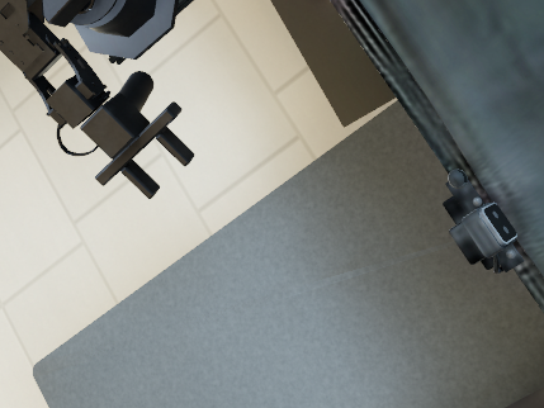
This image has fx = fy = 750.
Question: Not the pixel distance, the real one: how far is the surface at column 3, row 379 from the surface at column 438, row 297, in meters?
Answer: They're about 1.18 m apart.

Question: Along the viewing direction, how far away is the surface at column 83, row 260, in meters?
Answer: 1.92 m.

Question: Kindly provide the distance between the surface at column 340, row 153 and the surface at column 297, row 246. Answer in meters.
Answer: ~0.23 m

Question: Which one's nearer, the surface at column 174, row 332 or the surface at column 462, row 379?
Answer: Pretty sure it's the surface at column 462, row 379.

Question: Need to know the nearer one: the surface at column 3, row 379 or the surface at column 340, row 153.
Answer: The surface at column 340, row 153 is nearer the lens.

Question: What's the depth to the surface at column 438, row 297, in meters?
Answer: Roughly 1.56 m.

